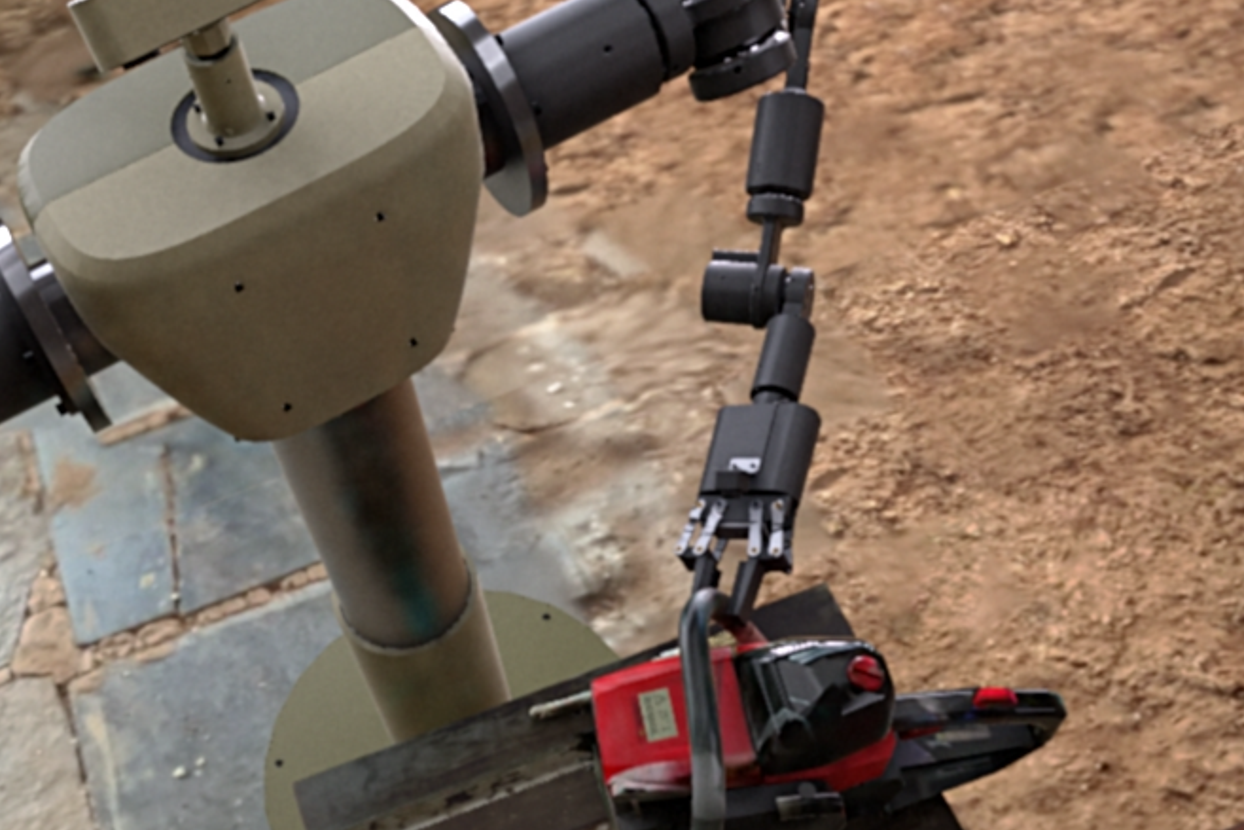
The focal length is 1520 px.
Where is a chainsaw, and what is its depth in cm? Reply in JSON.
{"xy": [782, 696], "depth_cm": 125.5}
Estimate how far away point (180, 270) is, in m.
0.999
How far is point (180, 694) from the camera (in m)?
2.678
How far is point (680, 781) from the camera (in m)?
1.271
